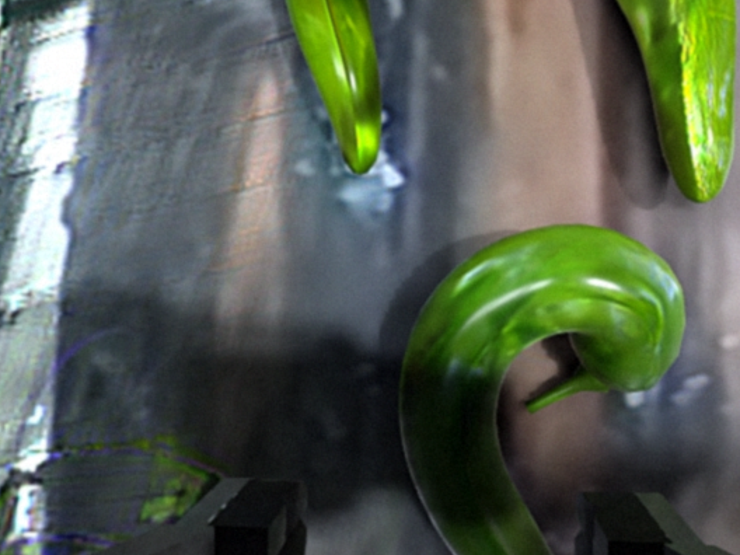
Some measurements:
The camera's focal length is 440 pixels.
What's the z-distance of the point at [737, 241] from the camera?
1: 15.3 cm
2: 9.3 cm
1
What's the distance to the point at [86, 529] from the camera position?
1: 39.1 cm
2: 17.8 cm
2
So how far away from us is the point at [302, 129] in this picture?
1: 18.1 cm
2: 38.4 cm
1
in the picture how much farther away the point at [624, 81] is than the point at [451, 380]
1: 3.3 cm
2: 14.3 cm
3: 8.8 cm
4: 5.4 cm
1
